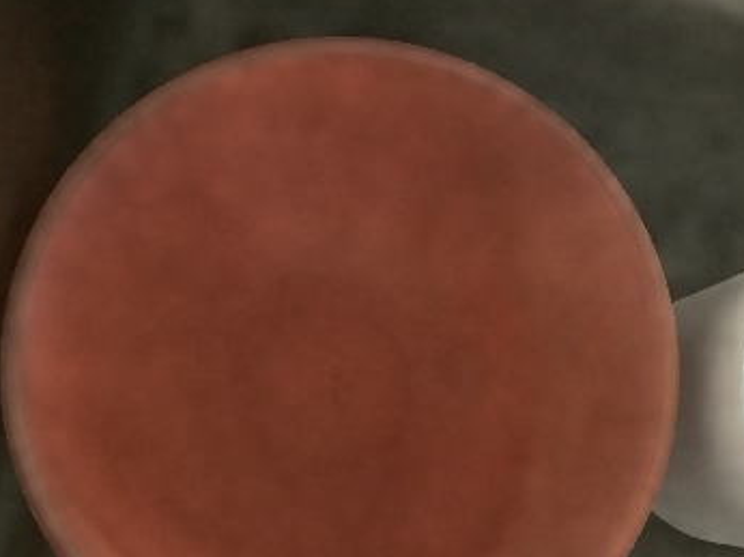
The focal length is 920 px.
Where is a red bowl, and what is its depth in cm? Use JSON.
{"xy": [373, 388], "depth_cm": 27.2}
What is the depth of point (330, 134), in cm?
24.1
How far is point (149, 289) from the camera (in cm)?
24.4
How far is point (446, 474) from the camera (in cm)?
26.5
